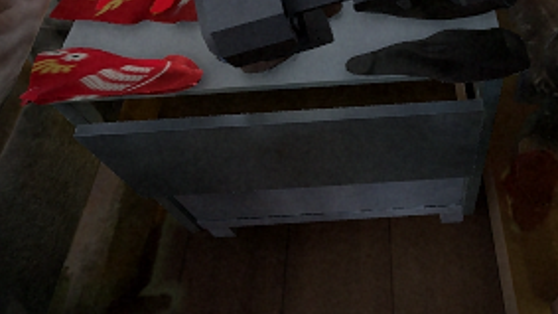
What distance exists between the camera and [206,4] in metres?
0.222

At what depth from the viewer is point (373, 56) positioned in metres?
0.431

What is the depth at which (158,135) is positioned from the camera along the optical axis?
1.621ft

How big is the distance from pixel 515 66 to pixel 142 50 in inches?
13.89

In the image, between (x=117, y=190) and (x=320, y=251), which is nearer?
(x=320, y=251)

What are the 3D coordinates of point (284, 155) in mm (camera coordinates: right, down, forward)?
(11, -3, 510)

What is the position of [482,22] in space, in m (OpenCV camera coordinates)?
(0.194, -0.128, 0.426)

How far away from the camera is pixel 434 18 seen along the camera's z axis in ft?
1.426

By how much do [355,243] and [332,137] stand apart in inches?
14.33

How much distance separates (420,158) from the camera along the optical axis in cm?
49.7

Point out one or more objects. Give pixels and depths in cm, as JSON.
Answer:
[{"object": "red patterned sock", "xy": [129, 76], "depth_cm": 48.1}, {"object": "black sock", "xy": [468, 66], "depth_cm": 39.9}]

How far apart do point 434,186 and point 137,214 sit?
1.726 ft

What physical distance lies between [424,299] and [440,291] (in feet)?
0.087

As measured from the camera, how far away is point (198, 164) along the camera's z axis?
0.541 metres

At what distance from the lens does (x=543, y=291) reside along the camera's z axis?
60.0 centimetres

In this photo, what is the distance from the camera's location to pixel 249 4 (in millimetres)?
217
